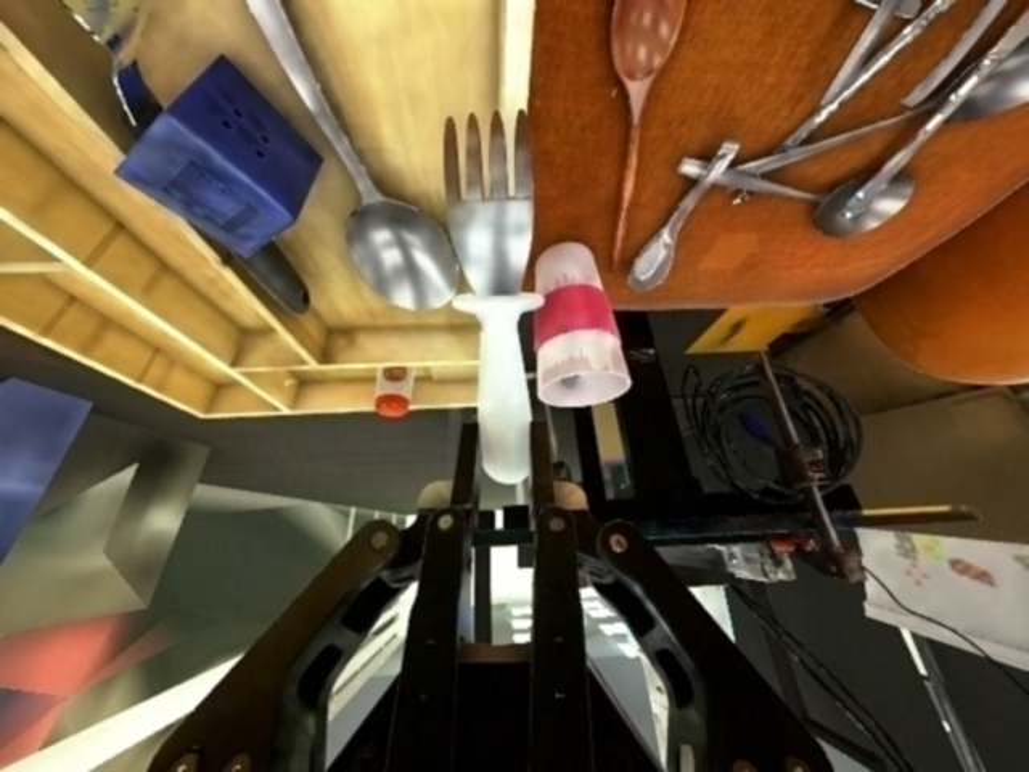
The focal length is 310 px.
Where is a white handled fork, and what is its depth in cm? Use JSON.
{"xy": [489, 229], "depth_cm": 9.5}
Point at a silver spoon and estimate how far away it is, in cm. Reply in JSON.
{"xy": [647, 274], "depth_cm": 37.4}
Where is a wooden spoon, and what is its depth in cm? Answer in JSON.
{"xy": [651, 45], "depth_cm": 20.2}
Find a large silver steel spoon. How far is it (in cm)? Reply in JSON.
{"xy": [377, 250], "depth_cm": 18.8}
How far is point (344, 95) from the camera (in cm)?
13.0
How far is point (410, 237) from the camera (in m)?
0.186
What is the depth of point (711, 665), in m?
0.070
